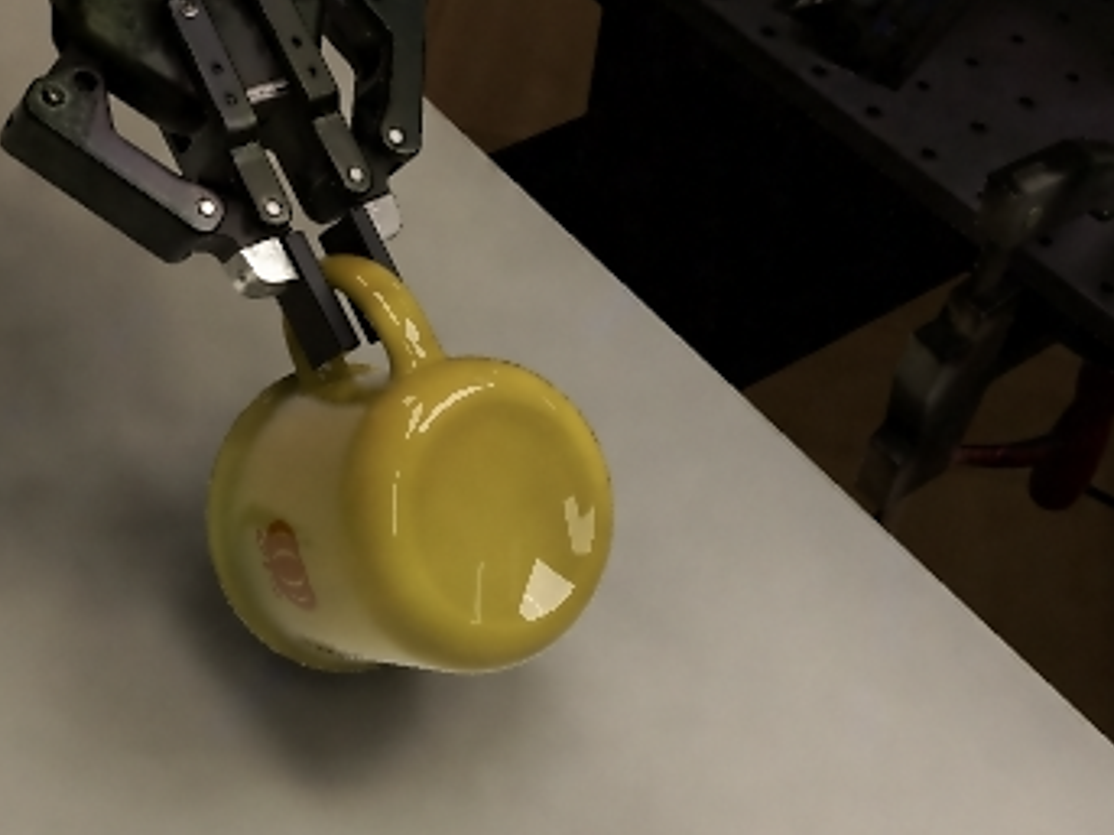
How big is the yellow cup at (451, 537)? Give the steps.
Real size: about 12.1 cm
Edges: (247, 405), (579, 620)
Size in the image = sqrt((579 - 247)^2 + (620 - 405)^2) = 396 px
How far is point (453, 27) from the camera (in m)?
2.00
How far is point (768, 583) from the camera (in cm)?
60.4
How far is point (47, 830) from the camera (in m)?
0.52
